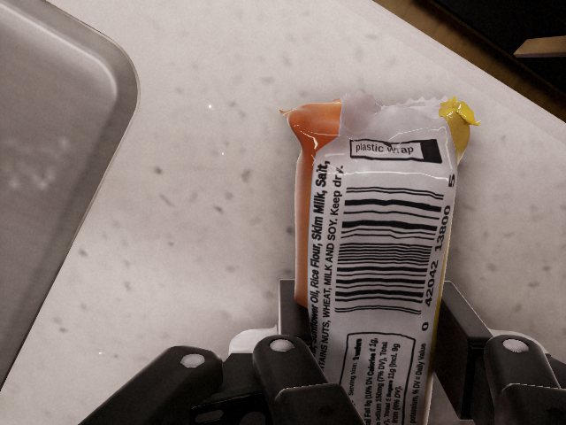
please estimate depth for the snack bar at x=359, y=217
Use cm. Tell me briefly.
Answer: The snack bar at x=359, y=217 sits about 13.6 cm away.
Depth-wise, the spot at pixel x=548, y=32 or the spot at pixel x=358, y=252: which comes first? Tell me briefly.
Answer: The spot at pixel x=358, y=252 is in front.
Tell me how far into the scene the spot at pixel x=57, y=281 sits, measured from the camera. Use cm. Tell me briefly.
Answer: I'd say 16.6 cm.
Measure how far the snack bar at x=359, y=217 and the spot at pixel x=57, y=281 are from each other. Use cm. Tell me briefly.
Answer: Looks like 9.0 cm.
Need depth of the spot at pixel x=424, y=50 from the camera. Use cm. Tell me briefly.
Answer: About 14.9 cm from the camera.
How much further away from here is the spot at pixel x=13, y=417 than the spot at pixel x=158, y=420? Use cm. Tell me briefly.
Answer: By about 8.0 cm.
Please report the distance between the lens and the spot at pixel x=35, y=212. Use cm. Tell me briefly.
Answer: Depth: 15.5 cm.
